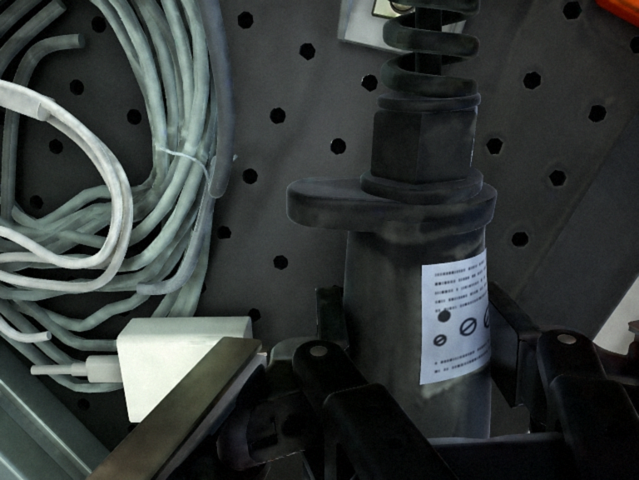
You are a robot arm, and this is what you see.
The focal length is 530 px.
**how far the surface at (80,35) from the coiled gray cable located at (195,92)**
roughly 5 cm

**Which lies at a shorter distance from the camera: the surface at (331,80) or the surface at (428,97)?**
the surface at (428,97)

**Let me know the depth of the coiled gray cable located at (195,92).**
roughly 18 cm

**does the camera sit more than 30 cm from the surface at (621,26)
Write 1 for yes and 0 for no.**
0

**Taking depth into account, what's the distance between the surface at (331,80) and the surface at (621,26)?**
roughly 10 cm

